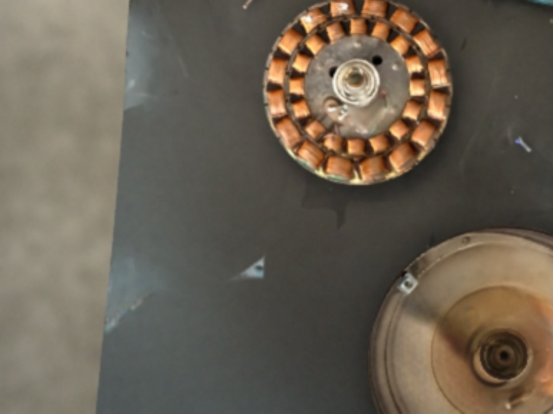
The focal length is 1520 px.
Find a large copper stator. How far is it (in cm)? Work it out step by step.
Pixel: (356, 132)
Opposite edges: (262, 89), (452, 89)
Span in the image = 452 - 262 = 190 px
Real span ≈ 14.6 cm
Distance = focal length * real span / span in the image = 1520 * 14.6 / 190 = 116.8 cm
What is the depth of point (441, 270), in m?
1.163
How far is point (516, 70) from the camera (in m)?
1.206
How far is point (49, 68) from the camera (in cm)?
197.1
